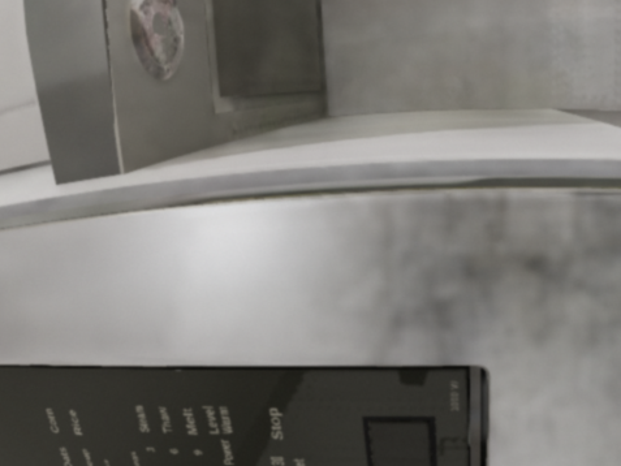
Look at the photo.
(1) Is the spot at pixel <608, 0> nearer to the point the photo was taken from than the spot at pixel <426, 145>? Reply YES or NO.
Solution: NO
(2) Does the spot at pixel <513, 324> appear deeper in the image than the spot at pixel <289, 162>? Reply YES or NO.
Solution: NO
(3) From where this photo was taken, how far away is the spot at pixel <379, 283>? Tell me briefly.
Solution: That's 215 millimeters.
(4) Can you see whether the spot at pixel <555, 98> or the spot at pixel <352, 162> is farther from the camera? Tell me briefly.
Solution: The spot at pixel <555, 98> is the farther one.
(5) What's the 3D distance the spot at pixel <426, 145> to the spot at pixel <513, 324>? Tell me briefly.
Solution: About 115 millimeters.
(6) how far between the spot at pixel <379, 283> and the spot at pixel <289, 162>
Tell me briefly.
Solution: About 79 millimeters apart.
